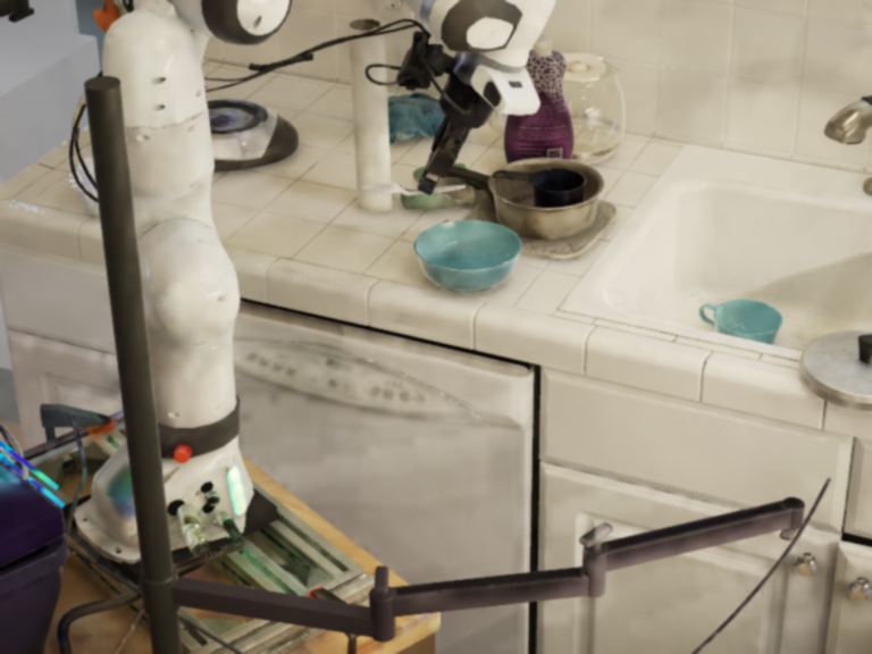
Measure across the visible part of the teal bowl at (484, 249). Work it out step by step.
Actual span ~ 13.3 cm
Edge pixels: (417, 256), (517, 256)
Apparent span = 517 - 417 = 100 px
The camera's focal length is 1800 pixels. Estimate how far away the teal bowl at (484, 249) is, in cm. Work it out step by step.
Depth = focal length * actual span / apparent span = 1800 * 13.3 / 100 = 239.4 cm
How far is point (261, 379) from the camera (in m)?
2.586
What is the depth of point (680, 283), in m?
2.772
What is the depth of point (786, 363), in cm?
225.8
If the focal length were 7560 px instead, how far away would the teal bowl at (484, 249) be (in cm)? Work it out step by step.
Depth = focal length * actual span / apparent span = 7560 * 13.3 / 100 = 1005.5 cm
